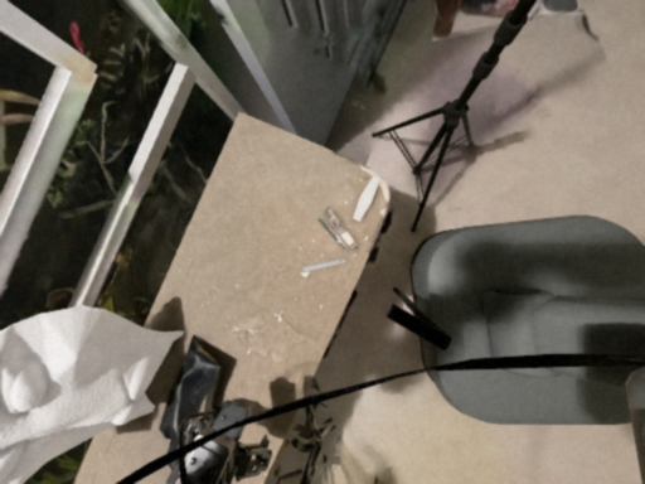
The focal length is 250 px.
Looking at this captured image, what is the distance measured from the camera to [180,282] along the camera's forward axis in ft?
1.778

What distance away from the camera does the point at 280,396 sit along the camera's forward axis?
0.496m

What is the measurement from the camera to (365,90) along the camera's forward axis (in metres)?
1.077

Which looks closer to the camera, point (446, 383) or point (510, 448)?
point (446, 383)

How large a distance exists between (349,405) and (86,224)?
1.502 meters

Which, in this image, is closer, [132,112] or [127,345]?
[127,345]

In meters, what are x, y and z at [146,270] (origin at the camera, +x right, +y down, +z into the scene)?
(-0.829, 0.134, 1.194)

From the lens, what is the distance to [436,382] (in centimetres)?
77.0

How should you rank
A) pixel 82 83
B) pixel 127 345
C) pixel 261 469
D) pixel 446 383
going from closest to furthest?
pixel 82 83 < pixel 261 469 < pixel 127 345 < pixel 446 383

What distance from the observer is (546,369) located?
0.588m

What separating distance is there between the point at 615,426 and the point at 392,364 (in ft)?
2.513

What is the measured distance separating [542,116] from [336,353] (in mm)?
1220

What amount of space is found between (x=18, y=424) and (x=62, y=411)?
0.040m

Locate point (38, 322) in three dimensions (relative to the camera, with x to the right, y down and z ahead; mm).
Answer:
(-391, 110, 348)

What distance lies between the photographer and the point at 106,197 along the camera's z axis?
4.101ft

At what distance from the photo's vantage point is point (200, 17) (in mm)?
1221

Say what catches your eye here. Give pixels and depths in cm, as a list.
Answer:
- white offcut (363, 203): 48.2 cm
- narrow rectangular blade case (328, 213): 49.3 cm
- metal railing (58, 116): 30.9 cm
- black tripod stand (455, 112): 56.8 cm
- black cylindrical bar (428, 330): 41.2 cm

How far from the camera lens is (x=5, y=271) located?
12.66 inches
